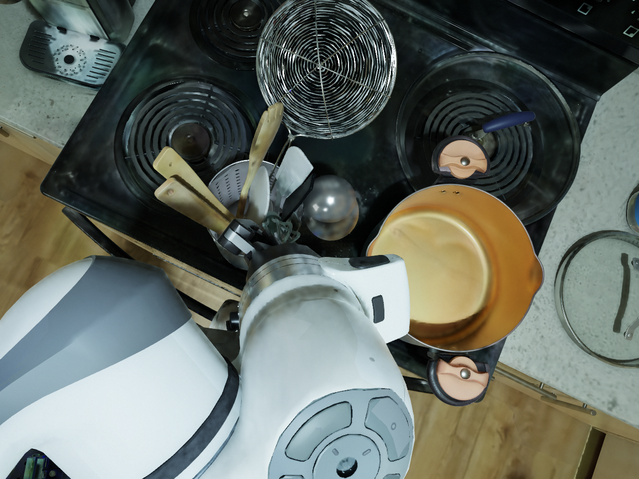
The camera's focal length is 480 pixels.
the white spatula seen at <289, 178> range from camera: 56 centimeters
the wire skimmer seen at <265, 97> range from camera: 54 centimeters
the wooden utensil seen at <272, 122> range from camera: 51 centimeters
the wooden utensils seen at <165, 194> range from camera: 47 centimeters
pixel <289, 245> range from camera: 41 centimeters
pixel <312, 189> range from camera: 55 centimeters
depth at pixel <409, 57>: 83 centimeters
